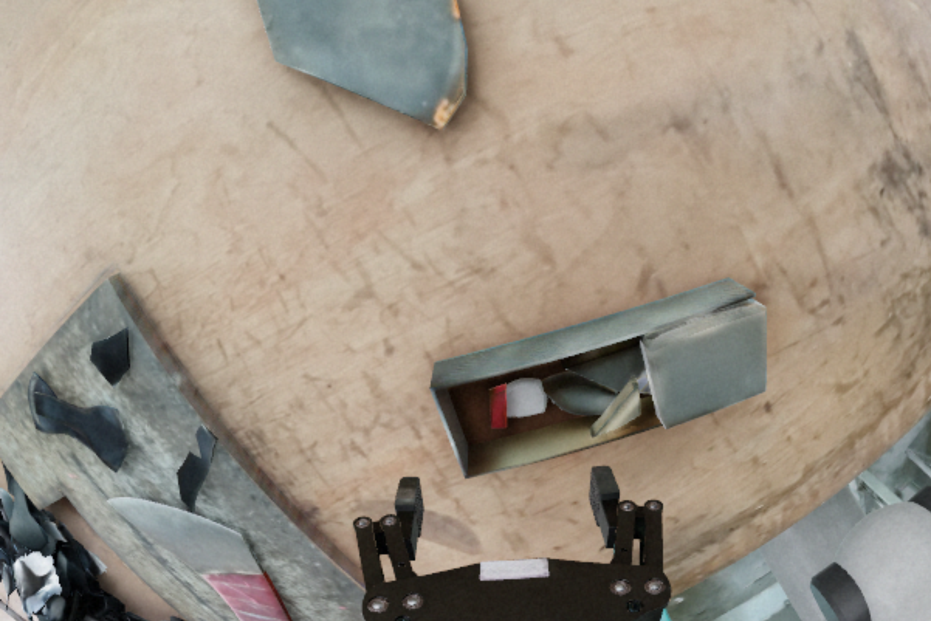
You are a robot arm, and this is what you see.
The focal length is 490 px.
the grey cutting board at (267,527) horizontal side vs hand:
left
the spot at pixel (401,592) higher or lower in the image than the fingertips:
lower
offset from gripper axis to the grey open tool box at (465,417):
1.8 cm left / 1.3 cm down
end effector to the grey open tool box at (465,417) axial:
8.2 cm
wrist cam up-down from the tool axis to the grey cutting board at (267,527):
10.3 cm down
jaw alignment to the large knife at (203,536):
21.0 cm left / 12.1 cm down
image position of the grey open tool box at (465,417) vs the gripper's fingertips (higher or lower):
higher
